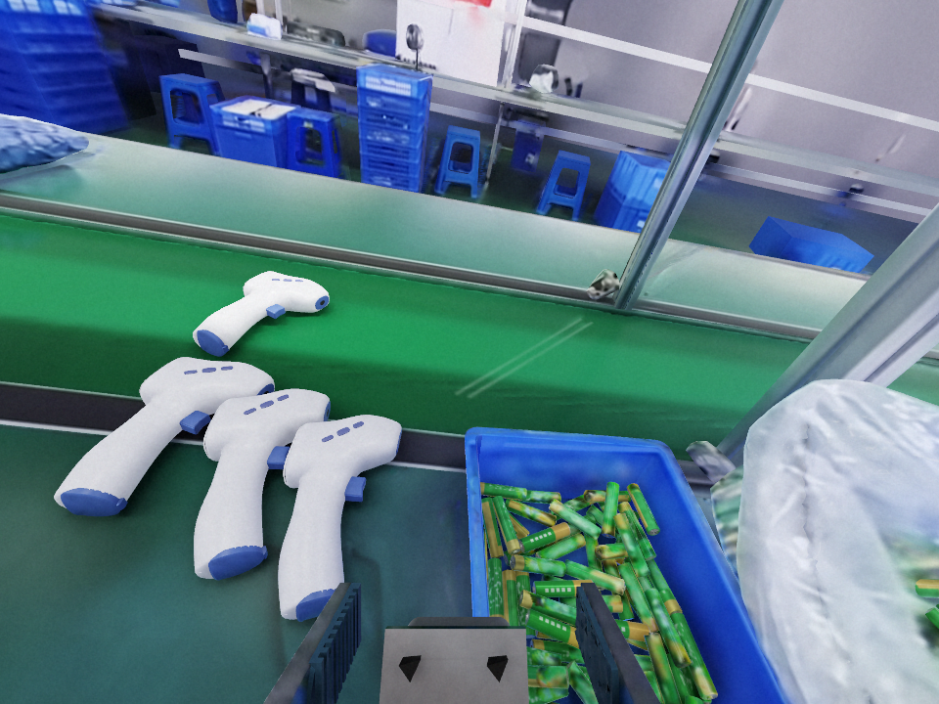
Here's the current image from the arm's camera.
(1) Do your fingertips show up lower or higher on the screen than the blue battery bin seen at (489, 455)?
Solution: In the image, the fingertips appear lower than the blue battery bin seen at (489, 455).
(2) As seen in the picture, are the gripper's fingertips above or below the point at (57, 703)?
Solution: The gripper's fingertips appear above the point at (57, 703) in the picture.
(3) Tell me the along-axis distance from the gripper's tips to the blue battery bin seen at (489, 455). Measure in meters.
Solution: Around 0.149 meters forward.
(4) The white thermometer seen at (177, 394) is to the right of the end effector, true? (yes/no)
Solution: no
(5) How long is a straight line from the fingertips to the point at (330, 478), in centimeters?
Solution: 17.5 centimeters, roughly.
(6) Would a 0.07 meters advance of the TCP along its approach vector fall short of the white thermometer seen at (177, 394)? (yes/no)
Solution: yes
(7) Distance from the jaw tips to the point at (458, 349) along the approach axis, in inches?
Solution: The point at (458, 349) is 13.9 inches ahead.
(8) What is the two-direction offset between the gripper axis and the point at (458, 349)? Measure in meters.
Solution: You'd move 0.021 meters left and 0.107 meters up.
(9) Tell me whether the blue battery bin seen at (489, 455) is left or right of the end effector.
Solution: Hmm, right.
